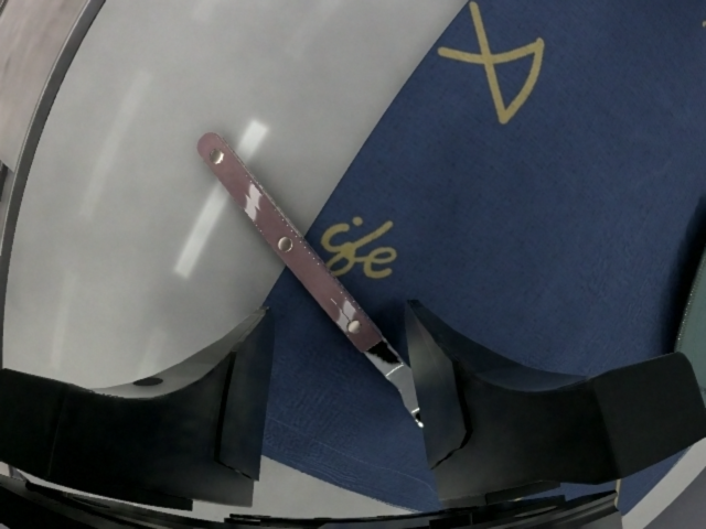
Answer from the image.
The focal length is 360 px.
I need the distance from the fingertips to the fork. 2.0 centimetres
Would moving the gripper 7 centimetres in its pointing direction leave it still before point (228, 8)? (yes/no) yes
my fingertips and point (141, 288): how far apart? 10.2 centimetres
